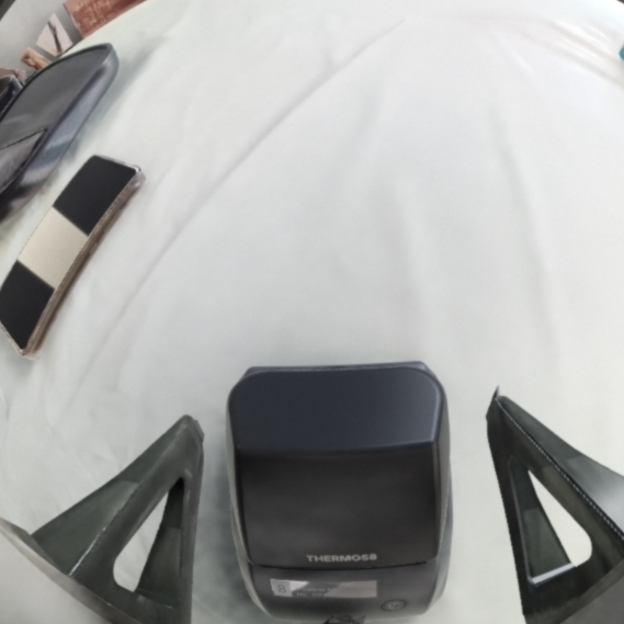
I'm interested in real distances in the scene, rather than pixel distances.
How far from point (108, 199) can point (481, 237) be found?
0.874 ft

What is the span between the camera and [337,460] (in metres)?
0.100

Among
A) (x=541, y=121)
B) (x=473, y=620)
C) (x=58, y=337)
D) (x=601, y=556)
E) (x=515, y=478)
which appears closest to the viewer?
(x=601, y=556)

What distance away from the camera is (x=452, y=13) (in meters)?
0.309

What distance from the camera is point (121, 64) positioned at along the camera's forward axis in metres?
0.332

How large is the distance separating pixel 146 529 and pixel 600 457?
0.264 meters

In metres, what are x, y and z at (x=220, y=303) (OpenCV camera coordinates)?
(-0.053, -0.005, 0.196)

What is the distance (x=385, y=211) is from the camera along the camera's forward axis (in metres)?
0.205

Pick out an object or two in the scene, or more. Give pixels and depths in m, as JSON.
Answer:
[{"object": "smartphone", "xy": [53, 273], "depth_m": 0.203}, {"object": "label printer", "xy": [347, 525], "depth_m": 0.098}]

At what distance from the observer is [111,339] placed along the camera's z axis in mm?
195

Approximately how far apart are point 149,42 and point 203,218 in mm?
380

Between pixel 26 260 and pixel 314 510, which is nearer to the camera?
pixel 314 510

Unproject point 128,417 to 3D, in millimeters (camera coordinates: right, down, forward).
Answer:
(-109, 63, 178)

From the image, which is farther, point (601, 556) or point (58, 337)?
point (58, 337)

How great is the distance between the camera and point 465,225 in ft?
0.645

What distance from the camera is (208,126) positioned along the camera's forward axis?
9.92 inches

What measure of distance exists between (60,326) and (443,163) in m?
0.299

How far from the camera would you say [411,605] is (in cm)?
10.6
